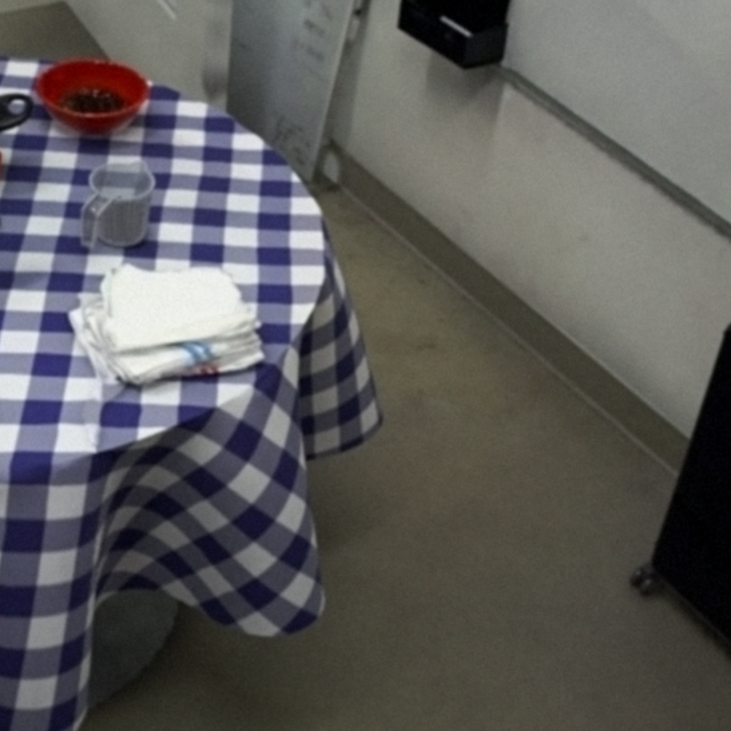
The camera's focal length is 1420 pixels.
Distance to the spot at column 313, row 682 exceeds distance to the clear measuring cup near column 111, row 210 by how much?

1.5 feet

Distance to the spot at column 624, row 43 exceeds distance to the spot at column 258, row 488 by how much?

2.3 feet

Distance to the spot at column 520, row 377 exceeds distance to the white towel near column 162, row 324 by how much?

4.0 feet

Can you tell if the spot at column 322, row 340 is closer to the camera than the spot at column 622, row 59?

Yes

